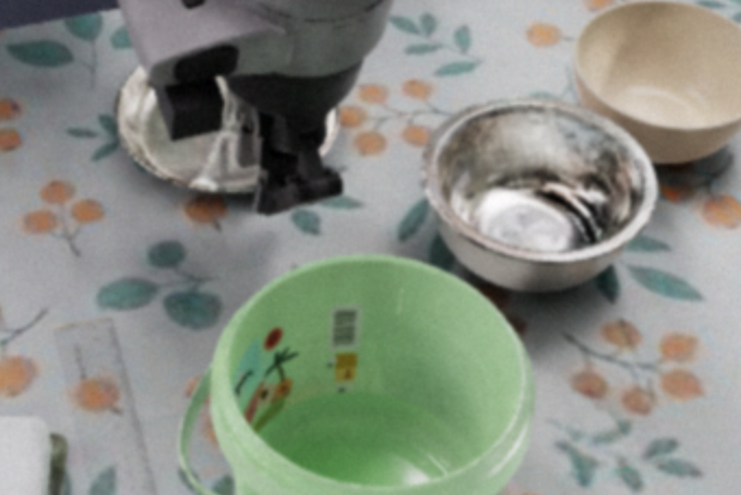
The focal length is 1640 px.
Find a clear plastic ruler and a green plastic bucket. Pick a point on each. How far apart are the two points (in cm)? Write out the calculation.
Clear plastic ruler: pixel (120, 487), depth ~ 83.2 cm
Green plastic bucket: pixel (375, 439), depth ~ 85.6 cm
Difference in the image plane ~ 13.3 cm
Depth difference = 85.6 - 83.2 = 2.4 cm
Distance = sqrt(difference in the image plane**2 + depth difference**2) = sqrt(13.3**2 + 2.4**2) = 13.5 cm
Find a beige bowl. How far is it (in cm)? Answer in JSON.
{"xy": [707, 83], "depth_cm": 102.3}
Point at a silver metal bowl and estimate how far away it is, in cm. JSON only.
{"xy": [504, 177], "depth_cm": 96.9}
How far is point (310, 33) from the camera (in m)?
0.744
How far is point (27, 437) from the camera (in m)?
0.827
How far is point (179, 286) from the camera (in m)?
0.924
